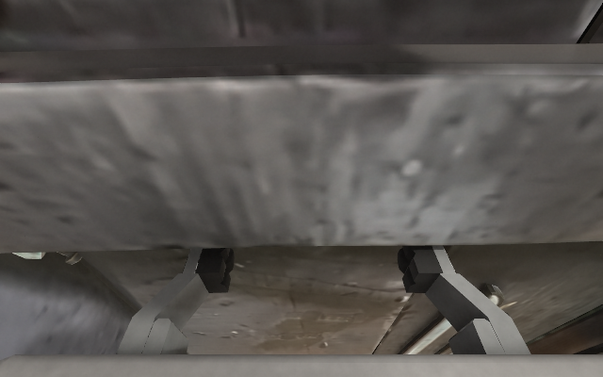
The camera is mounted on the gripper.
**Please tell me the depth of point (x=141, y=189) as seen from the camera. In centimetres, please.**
About 8.1 centimetres.

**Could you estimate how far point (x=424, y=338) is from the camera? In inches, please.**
About 9.3 inches.

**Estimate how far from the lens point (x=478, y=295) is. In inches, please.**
About 3.7 inches.

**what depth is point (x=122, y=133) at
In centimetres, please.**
About 6.8 centimetres.

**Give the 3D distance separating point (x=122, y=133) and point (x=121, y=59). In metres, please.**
About 0.018 metres.

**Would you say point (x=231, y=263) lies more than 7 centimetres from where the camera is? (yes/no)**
Yes.

